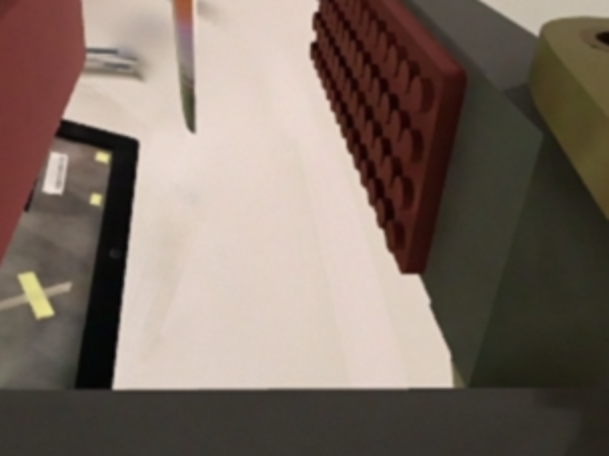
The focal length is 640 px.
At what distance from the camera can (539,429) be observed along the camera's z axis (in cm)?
2.5

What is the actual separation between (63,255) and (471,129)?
385 millimetres

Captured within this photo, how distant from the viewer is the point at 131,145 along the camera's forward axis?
0.500 metres

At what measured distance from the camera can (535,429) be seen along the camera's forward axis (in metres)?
0.025

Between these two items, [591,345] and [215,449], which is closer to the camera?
[215,449]

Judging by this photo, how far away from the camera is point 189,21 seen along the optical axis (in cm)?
16.0

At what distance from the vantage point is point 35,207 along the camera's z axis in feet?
1.360

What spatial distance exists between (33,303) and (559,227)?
0.365 meters

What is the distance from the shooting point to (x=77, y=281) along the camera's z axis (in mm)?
389

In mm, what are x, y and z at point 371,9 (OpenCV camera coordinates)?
(7, -25, 71)

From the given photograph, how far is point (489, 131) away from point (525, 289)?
0.012m

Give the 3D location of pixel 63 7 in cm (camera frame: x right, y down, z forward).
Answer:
(-3.4, -3.1, 8.3)

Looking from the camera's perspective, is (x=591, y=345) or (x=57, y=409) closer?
(x=57, y=409)

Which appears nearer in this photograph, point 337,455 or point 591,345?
point 337,455

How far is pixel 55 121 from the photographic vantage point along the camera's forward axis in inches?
3.17

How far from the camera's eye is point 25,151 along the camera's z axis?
0.067 metres

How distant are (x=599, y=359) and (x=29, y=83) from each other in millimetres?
60

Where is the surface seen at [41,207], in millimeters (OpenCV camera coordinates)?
(-180, -14, 417)

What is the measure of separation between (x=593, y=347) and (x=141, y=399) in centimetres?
4.1

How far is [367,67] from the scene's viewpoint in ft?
0.233
